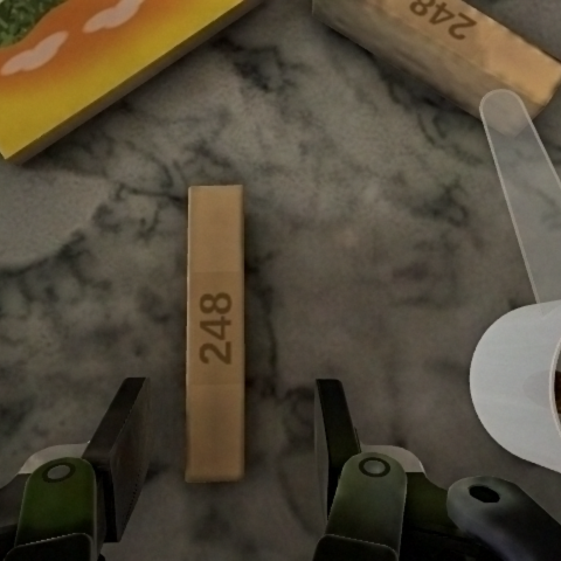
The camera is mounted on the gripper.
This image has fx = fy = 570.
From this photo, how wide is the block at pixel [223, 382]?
0.6 in

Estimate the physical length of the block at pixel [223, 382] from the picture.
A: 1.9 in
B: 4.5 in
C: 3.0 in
C: 3.0 in

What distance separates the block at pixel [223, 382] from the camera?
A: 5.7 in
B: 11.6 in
A: 5.7 in

